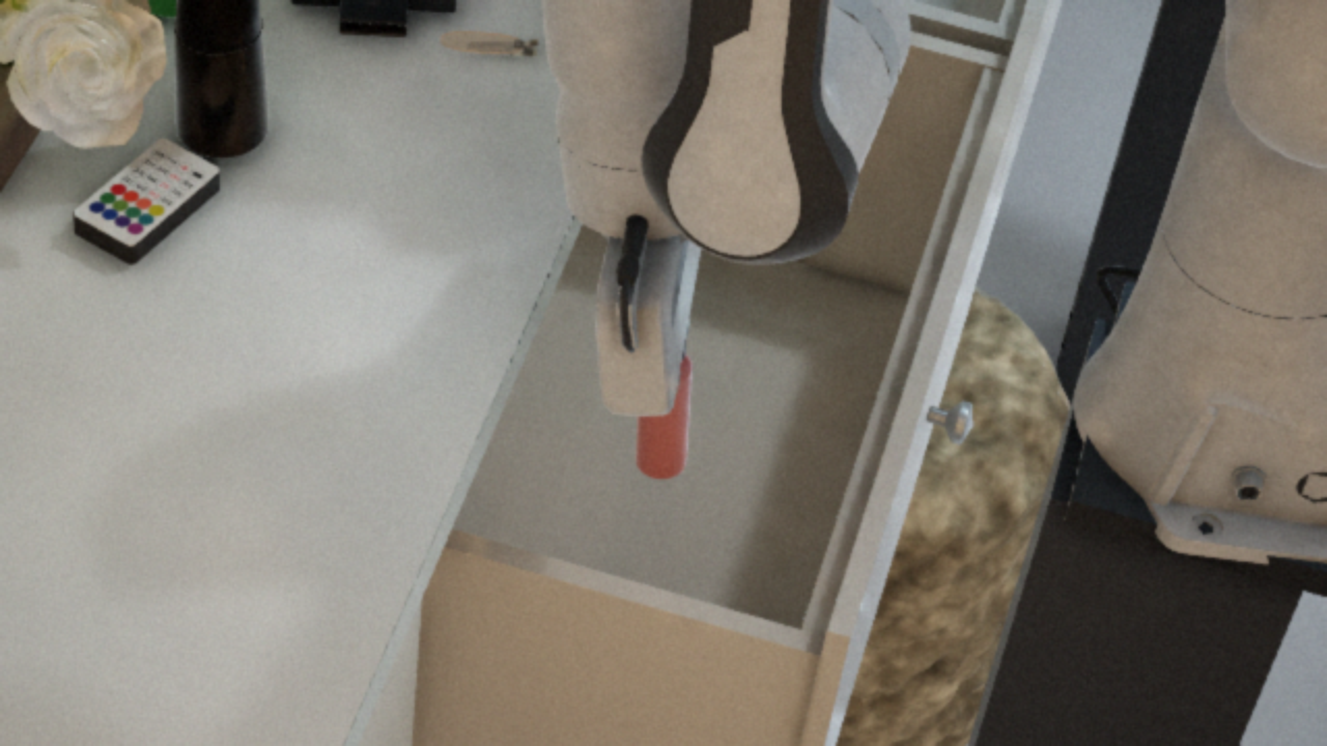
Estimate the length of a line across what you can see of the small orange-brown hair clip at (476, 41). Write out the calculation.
True size ≈ 5.8 cm
Edges: (439, 40), (538, 45)
Size in pixels = √((538 − 439)² + (45 − 40)²) = 99 px
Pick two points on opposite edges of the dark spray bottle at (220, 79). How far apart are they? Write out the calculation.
True size ≈ 5.1 cm
Edges: (174, 79), (267, 79)
Size in pixels = 267 − 174 = 93 px
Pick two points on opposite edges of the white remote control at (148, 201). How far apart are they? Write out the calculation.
True size ≈ 4.5 cm
Edges: (122, 172), (174, 231)
Size in pixels = √((174 − 122)² + (231 − 172)²) = 79 px
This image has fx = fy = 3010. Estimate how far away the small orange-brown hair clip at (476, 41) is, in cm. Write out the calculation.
Depth = focal length × true size ÷ size in pixels = 3010 × 5.8 ÷ 99 = 176.3 cm
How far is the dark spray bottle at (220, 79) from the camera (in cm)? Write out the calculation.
Depth = focal length × true size ÷ size in pixels = 3010 × 5.1 ÷ 93 = 165.1 cm
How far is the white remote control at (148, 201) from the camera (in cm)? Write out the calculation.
Depth = focal length × true size ÷ size in pixels = 3010 × 4.5 ÷ 79 = 171.5 cm
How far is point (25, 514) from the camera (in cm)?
150.3
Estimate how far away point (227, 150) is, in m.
1.679
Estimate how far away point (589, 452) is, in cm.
194.7
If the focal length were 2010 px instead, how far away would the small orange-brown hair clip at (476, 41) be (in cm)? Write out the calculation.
Depth = focal length × true size ÷ size in pixels = 2010 × 5.8 ÷ 99 = 117.8 cm
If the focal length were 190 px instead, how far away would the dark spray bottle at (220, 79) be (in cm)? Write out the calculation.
Depth = focal length × true size ÷ size in pixels = 190 × 5.1 ÷ 93 = 10.4 cm
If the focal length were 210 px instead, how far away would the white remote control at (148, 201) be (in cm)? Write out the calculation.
Depth = focal length × true size ÷ size in pixels = 210 × 4.5 ÷ 79 = 12.0 cm
